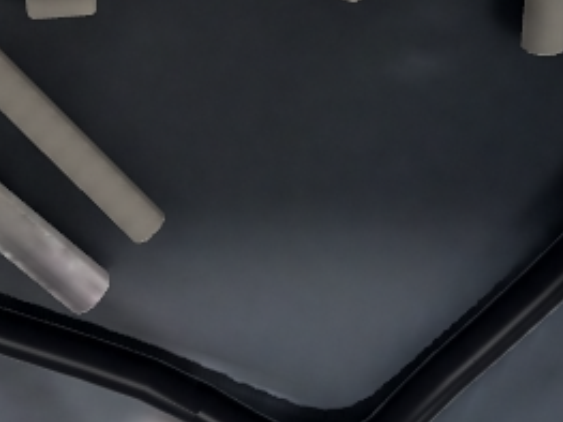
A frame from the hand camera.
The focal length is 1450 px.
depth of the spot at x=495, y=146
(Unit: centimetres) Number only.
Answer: 16
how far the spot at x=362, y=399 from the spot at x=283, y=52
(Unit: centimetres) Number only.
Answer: 4
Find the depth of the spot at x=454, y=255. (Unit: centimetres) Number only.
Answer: 17
